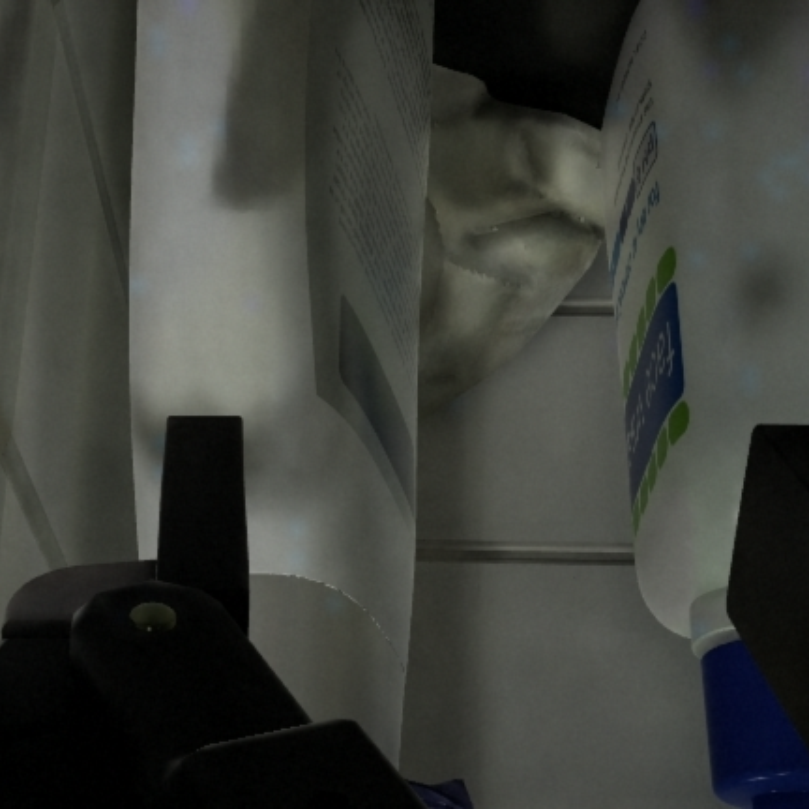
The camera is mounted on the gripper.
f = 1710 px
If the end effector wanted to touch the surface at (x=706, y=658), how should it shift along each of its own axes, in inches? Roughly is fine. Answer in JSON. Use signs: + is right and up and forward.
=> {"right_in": 3, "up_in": -4, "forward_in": 6}
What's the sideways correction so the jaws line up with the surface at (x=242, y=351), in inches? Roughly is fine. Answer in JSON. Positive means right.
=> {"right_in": -1}
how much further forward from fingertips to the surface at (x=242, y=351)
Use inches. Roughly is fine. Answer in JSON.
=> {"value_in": 2}
